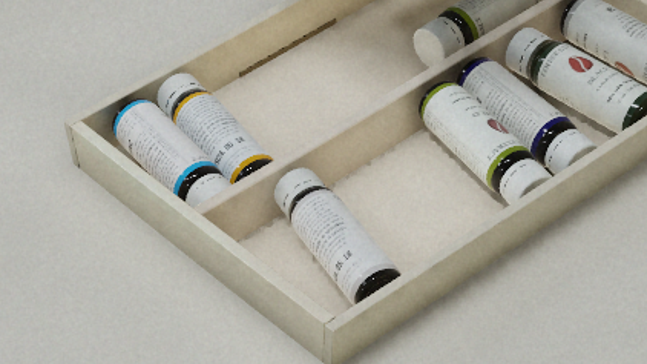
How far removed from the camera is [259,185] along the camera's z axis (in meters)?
0.79

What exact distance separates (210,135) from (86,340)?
11.3cm

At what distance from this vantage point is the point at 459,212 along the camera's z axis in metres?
0.81

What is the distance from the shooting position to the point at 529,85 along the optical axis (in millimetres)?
872

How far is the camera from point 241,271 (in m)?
0.76

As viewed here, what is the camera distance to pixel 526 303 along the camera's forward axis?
2.514 ft

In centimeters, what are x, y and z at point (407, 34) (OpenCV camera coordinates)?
(4.0, -7.1, 90.5)

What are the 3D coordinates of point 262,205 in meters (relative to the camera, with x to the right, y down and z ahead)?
(-0.026, 0.010, 0.799)

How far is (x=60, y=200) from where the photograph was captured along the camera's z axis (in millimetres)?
826

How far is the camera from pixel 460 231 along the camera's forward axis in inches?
31.42

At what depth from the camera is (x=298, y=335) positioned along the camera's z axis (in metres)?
0.75

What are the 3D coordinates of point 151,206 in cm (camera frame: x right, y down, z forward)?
(-7.4, 1.1, 79.8)

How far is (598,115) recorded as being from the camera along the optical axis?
2.736ft

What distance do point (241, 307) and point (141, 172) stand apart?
0.08m

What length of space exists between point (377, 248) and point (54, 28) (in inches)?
9.77
